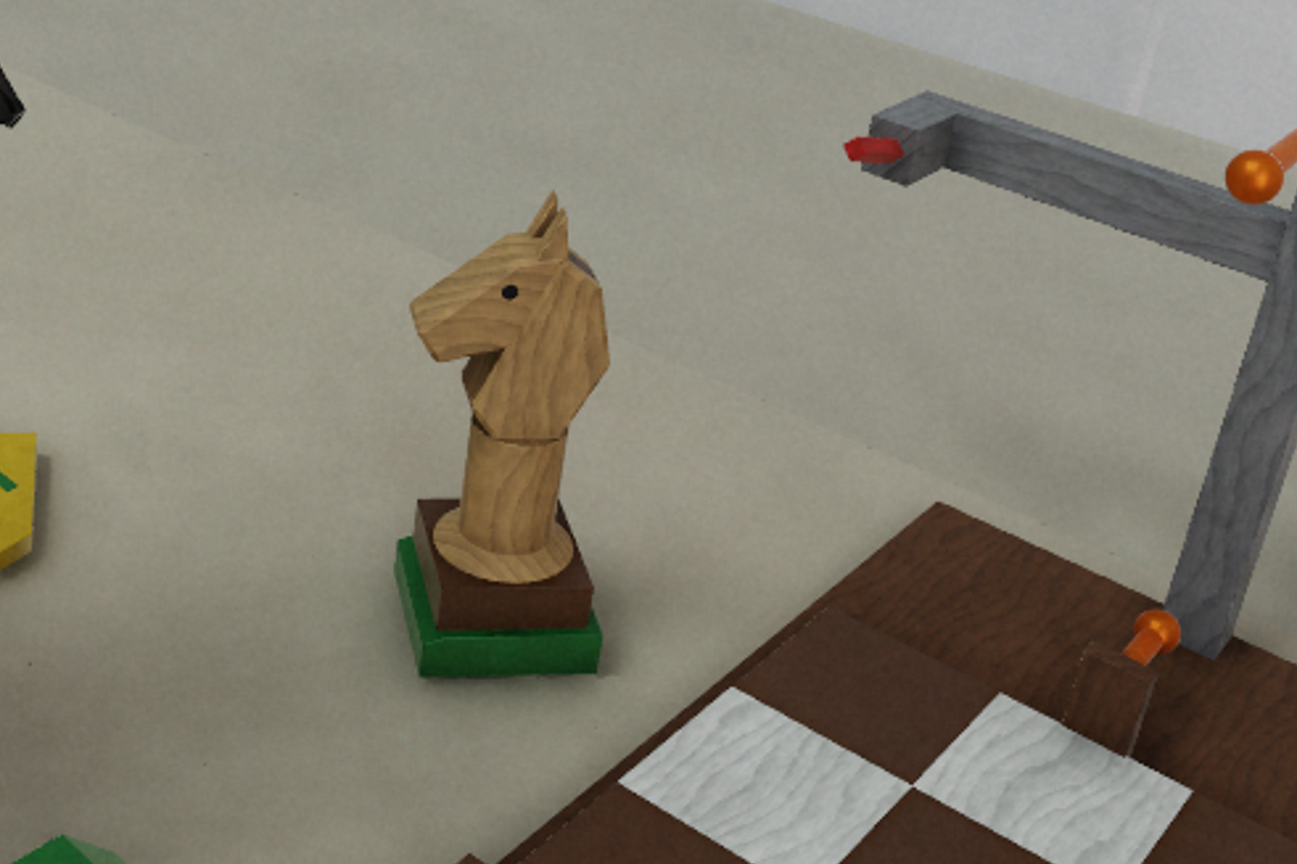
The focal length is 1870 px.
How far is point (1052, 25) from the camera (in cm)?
95.9
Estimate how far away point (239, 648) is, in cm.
46.2
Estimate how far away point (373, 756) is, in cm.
43.1
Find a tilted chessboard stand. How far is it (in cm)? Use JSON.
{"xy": [981, 725], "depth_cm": 44.3}
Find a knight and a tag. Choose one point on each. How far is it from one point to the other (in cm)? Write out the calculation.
Knight: pixel (519, 561), depth ≈ 45.9 cm
Tag: pixel (3, 484), depth ≈ 50.1 cm
Difference across the image ≈ 13.8 cm
Depth difference = 50.1 - 45.9 = 4.2 cm
Total distance = sqrt(difference across the image^2 + depth difference^2) = sqrt(13.8^2 + 4.2^2) = 14.4 cm
